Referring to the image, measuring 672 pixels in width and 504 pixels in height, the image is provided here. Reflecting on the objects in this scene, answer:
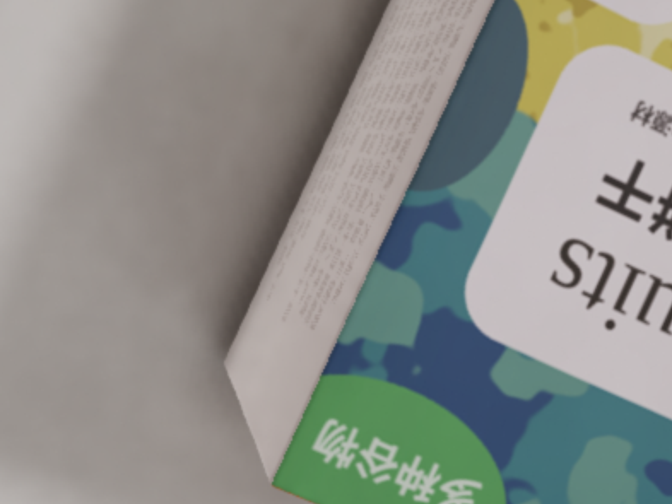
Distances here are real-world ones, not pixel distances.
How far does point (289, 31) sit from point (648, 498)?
97 mm

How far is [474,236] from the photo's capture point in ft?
0.495

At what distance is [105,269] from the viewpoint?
0.217 m

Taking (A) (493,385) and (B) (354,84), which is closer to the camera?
(A) (493,385)

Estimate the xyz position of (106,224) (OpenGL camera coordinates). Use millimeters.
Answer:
(-36, 4, -217)

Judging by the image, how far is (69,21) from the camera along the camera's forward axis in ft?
0.697

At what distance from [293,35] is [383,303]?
0.080 metres

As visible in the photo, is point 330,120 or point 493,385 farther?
point 330,120

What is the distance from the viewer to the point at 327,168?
0.206m

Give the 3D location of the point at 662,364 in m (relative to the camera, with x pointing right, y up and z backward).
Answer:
(0.037, -0.013, -0.156)

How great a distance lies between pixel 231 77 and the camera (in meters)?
0.217

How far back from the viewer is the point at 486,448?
0.154 metres

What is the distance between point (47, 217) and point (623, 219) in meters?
0.099

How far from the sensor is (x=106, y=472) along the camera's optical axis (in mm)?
221

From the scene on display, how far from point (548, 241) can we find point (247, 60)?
0.264 ft

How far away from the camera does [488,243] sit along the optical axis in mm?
151

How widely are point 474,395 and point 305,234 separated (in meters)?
0.053

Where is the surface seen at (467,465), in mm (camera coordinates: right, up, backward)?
(15, -24, -154)

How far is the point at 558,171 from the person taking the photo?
0.152m

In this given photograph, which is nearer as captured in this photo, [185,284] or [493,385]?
[493,385]

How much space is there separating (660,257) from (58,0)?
10.6 cm
